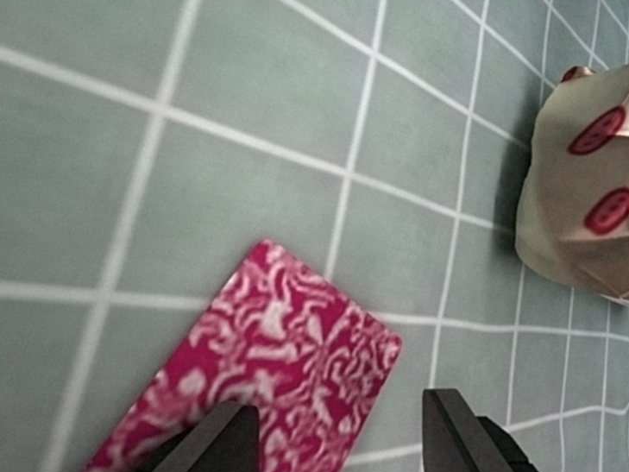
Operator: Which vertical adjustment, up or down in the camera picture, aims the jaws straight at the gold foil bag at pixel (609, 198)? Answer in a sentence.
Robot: It has to go up to point at the gold foil bag.
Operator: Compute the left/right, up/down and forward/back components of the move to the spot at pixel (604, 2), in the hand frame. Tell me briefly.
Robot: 16.1 cm right, 17.4 cm up and 11.3 cm forward.
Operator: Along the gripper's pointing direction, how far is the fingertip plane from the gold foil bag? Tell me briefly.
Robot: Around 3.1 cm to go.
